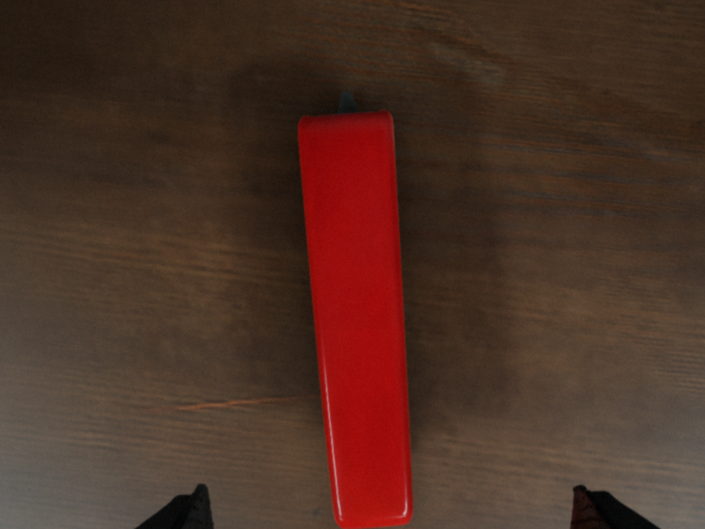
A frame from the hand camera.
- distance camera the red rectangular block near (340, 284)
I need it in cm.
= 15.0
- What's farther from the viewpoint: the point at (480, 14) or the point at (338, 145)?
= point at (480, 14)
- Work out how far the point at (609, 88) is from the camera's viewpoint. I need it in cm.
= 17.9
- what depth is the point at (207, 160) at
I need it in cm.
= 18.5
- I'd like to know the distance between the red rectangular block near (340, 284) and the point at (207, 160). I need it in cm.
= 6.2
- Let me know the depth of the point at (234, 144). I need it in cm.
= 18.5
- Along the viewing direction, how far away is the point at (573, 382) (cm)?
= 18.5
